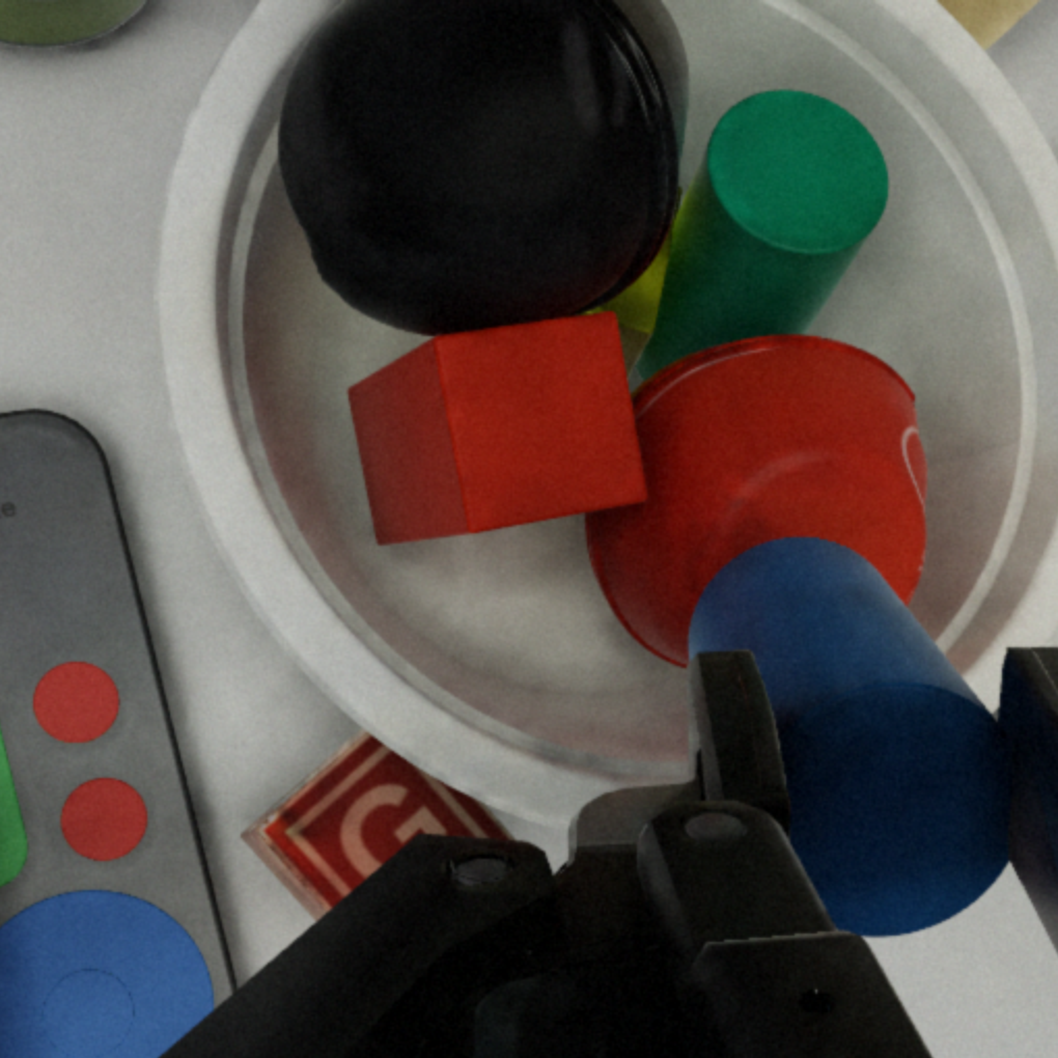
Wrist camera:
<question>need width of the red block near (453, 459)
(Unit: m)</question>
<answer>0.03</answer>
